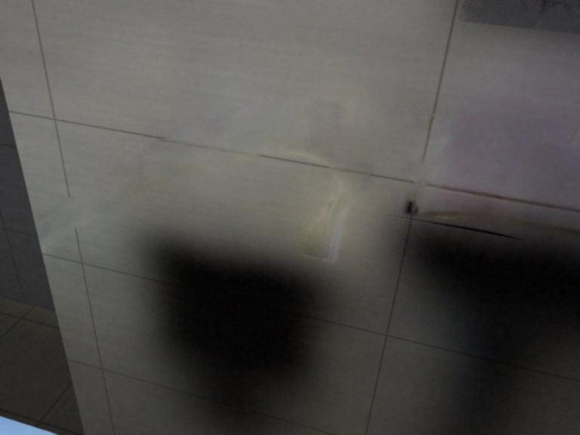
| the surface at (10,286) depth (m) | 1.76 |
| distance from the surface at (486,4) to the surface at (12,233) (m) | 1.53 |
| farther object (the surface at (15,276) | the surface at (4,140)) | surface at (15,276) |
| measured depth of the surface at (12,233) (m) | 1.63 |
| 3D dist the surface at (4,140) to the surface at (506,236) (m) | 1.33 |
| estimated 3D distance, the surface at (15,276) to the surface at (10,286) (m) | 0.06 |
| the surface at (506,236) camera distance (m) | 0.75 |
